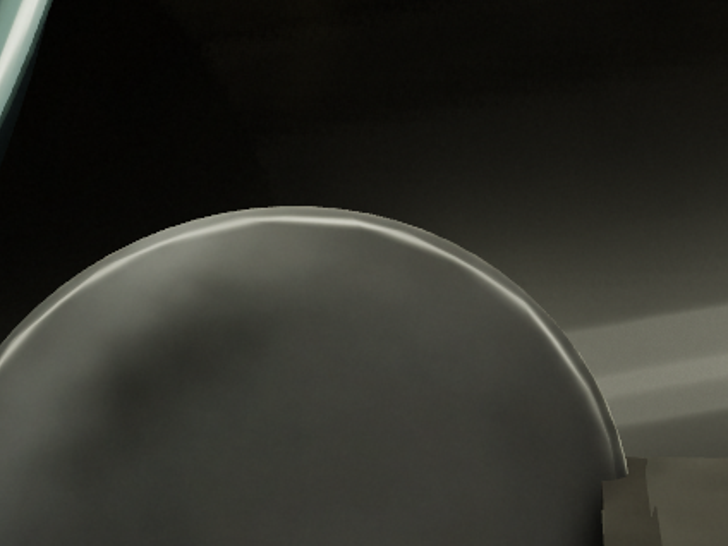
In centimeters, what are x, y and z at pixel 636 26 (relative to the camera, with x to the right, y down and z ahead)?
(4.3, -3.9, 40.1)

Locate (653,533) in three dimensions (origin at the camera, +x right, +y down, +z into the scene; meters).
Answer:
(0.014, 0.012, 0.120)

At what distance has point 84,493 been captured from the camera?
134mm

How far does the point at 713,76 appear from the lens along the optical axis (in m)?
0.397

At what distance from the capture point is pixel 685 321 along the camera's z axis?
0.383 meters

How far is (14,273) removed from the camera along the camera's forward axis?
1.288 ft

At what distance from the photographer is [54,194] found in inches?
15.63

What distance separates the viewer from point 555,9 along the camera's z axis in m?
0.403

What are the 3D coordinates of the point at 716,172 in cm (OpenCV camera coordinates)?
(5.5, -1.6, 39.1)

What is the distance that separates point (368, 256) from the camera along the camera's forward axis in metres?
0.138

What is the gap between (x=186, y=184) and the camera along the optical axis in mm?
396

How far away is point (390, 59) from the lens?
1.318 feet
